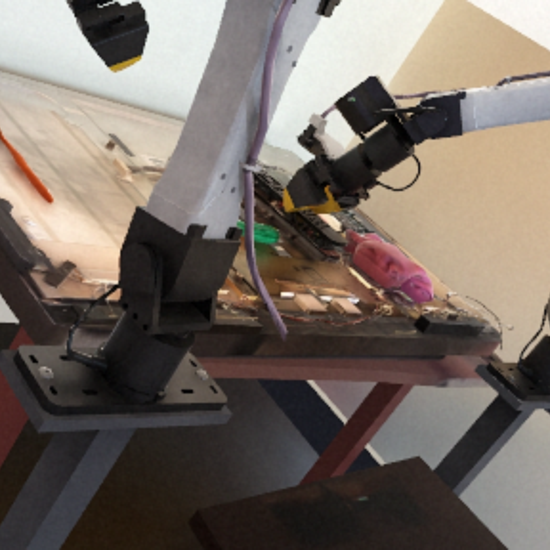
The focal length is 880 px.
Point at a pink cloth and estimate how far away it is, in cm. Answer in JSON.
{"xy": [392, 268], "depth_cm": 131.9}
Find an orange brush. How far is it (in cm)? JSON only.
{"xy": [37, 182], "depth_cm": 103.3}
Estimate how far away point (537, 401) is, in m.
1.237
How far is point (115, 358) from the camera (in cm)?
71.4
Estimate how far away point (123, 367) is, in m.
0.711
